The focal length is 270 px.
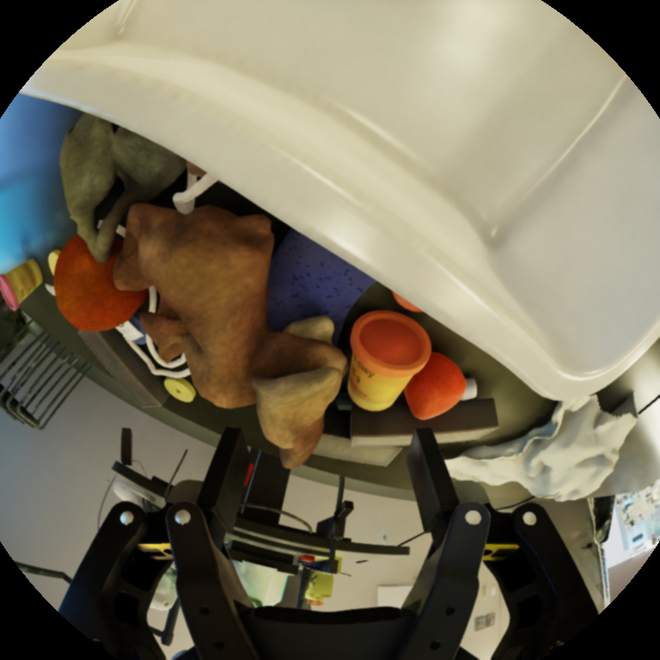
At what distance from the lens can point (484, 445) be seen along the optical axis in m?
0.273

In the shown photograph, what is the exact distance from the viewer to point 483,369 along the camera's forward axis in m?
0.203

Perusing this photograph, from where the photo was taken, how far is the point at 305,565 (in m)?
0.360

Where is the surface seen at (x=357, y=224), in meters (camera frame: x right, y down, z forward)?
(0.005, -0.021, 0.051)

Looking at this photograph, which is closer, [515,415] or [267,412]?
[267,412]

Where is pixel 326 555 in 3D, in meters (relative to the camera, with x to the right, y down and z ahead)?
(-0.008, 0.438, 0.396)

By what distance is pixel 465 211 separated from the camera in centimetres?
12.7

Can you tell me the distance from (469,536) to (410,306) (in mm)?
137

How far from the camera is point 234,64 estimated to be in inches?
3.47

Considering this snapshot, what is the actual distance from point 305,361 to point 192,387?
0.181 m

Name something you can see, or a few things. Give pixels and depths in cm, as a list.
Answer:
- yellow disc (179, 391): 27.0 cm
- white cloth (560, 461): 20.1 cm

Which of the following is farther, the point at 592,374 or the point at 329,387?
the point at 329,387

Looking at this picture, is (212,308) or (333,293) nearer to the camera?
(212,308)

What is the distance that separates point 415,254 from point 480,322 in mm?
27

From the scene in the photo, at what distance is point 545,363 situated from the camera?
2.67 inches

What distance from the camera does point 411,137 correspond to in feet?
0.365

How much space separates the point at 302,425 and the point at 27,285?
14.84 inches

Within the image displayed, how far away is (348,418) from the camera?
0.255m
